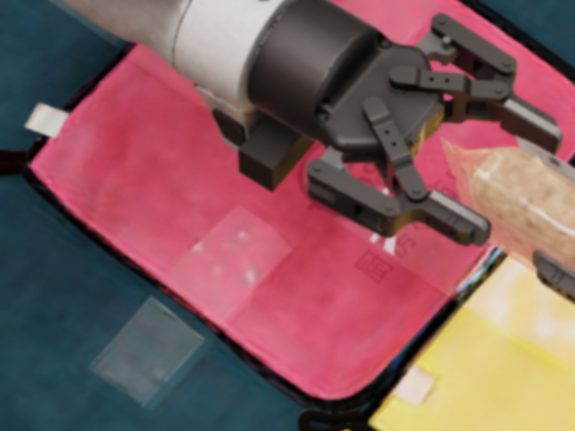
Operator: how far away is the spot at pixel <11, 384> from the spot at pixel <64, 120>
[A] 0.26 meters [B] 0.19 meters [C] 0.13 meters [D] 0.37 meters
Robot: B
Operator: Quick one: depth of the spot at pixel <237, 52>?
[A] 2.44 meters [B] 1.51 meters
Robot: B
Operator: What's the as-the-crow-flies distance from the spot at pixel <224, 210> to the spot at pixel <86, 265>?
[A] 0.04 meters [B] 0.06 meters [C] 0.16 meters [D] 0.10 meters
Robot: D
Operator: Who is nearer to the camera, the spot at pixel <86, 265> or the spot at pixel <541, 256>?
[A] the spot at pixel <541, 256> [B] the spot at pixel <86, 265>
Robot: A
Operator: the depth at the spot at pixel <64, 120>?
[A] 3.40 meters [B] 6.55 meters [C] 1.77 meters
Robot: C
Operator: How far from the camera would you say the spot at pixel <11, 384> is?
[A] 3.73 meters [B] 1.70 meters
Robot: B
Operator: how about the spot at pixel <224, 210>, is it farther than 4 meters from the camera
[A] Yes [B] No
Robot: B
